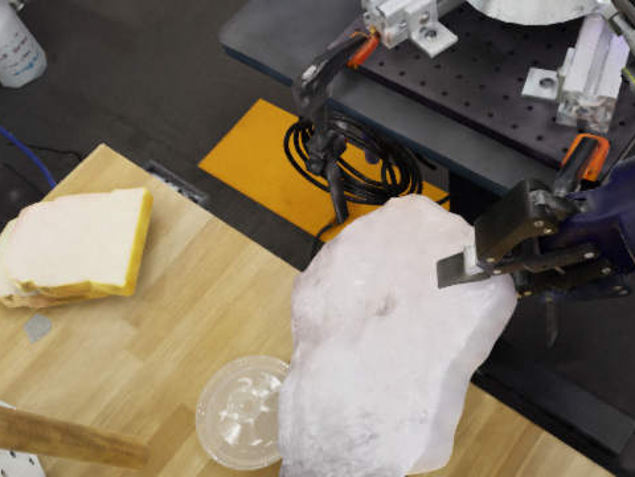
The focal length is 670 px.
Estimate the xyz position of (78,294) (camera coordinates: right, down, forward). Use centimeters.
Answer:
(-22.4, 5.3, 64.0)

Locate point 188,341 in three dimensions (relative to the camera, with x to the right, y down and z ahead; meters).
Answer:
(-0.115, 0.091, 0.605)

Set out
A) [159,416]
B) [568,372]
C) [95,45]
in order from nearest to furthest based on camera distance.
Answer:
1. [159,416]
2. [568,372]
3. [95,45]

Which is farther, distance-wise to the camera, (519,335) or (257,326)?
(519,335)

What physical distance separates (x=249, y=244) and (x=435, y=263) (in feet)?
0.771

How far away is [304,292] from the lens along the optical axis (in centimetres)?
54.4

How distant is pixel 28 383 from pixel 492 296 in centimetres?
42.8

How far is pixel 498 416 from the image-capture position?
0.516m

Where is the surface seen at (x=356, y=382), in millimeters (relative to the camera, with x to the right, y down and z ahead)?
(27, 100, 467)

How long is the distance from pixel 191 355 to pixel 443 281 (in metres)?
0.257

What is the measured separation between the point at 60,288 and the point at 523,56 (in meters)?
0.484

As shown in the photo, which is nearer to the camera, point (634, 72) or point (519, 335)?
point (634, 72)

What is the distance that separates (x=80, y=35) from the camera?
2.058 metres

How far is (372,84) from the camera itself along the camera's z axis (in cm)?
67.4

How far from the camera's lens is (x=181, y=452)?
1.816ft

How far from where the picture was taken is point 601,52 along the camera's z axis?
582mm

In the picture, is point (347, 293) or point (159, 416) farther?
point (159, 416)

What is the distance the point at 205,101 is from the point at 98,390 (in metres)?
1.314

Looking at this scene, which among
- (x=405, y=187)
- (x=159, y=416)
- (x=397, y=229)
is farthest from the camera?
(x=405, y=187)

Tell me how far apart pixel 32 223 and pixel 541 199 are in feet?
1.632

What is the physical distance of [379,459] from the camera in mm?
428

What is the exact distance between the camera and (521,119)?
1.974 feet

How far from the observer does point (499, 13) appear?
1.948 ft
